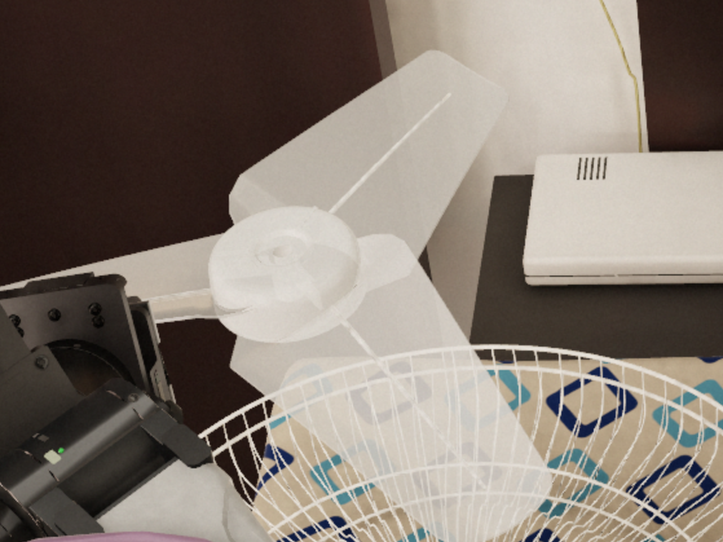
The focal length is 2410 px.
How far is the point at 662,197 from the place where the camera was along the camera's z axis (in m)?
1.842

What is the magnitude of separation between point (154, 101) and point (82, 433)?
918mm

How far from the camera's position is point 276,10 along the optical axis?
173.6cm

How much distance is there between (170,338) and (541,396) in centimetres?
52.1

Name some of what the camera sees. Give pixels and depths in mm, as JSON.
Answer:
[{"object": "white box", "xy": [697, 212], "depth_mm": 1823}, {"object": "translucent white fan blade", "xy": [386, 166], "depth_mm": 1248}]

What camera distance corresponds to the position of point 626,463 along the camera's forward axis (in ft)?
5.072

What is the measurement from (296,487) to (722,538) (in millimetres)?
279

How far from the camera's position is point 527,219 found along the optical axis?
1893mm

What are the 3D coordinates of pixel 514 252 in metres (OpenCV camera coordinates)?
(0.118, -0.014, 1.866)

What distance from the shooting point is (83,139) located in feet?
6.053

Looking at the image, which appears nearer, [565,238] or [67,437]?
[67,437]

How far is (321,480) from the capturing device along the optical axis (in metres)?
1.521

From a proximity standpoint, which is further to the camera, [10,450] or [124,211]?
[124,211]

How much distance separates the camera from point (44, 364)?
95.7 centimetres

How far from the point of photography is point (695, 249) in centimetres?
179.3

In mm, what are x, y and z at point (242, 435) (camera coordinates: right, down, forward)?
(-75, 104, 1527)

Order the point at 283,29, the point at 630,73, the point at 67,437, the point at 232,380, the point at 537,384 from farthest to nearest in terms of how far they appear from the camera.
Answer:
the point at 232,380
the point at 630,73
the point at 283,29
the point at 537,384
the point at 67,437

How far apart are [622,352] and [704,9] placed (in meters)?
0.266
